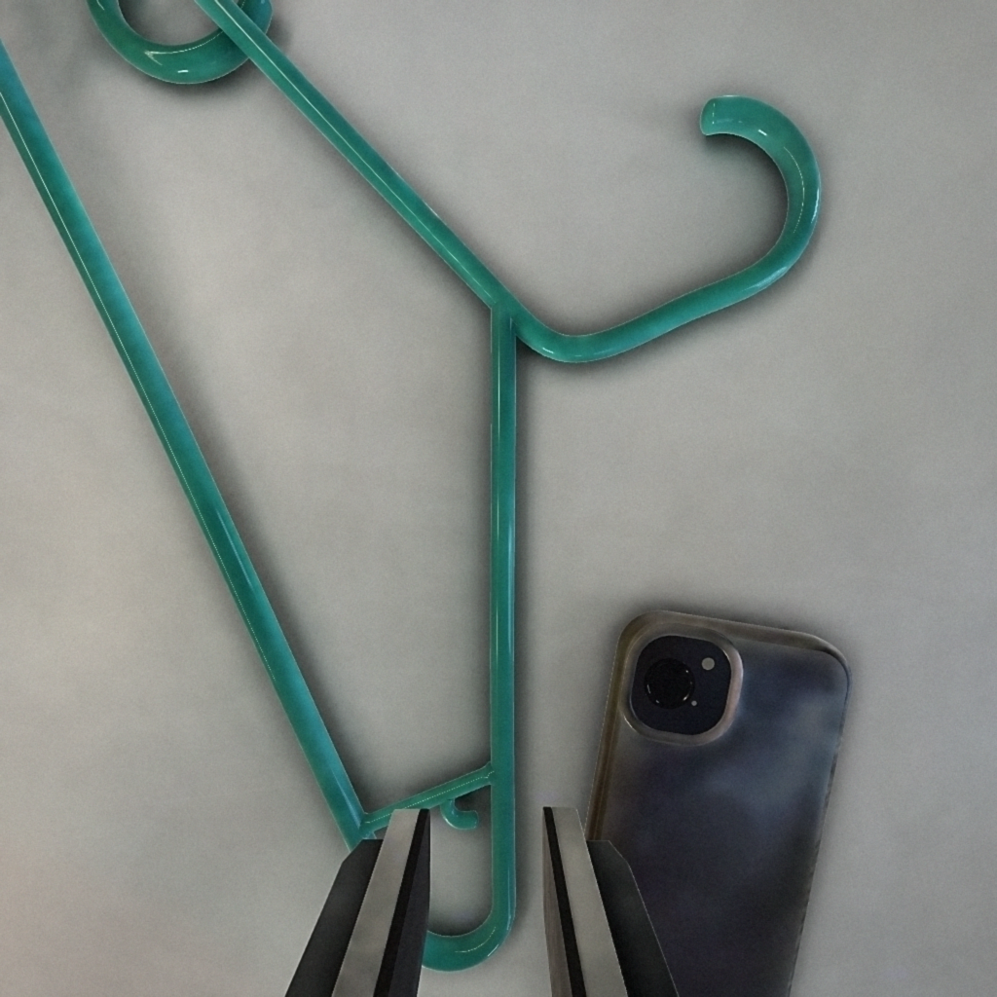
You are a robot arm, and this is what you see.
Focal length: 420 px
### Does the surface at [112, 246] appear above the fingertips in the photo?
Yes.

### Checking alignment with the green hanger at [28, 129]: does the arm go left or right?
Left.

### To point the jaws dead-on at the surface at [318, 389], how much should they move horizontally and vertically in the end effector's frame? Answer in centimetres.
Left: 6.1 centimetres, up: 10.2 centimetres.

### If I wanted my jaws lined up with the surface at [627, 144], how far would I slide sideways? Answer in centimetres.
Right: 4.6 centimetres.

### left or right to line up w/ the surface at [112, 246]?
Left.

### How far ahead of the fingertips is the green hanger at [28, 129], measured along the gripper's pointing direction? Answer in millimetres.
Approximately 56 millimetres.

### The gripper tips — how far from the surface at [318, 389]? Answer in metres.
Approximately 0.140 metres.

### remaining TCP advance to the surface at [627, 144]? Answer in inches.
Approximately 2.8 inches.

